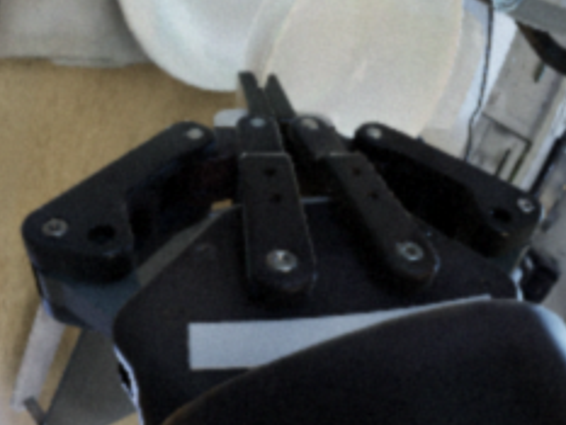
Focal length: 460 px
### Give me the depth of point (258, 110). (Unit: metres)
around 0.138 metres

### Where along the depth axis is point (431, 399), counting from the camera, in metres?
around 0.042 metres

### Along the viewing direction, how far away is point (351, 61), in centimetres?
around 24.2 centimetres

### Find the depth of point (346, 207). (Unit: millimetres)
around 99 millimetres

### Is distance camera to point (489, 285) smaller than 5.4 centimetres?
no

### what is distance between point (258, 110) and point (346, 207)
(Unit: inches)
around 2.1 inches

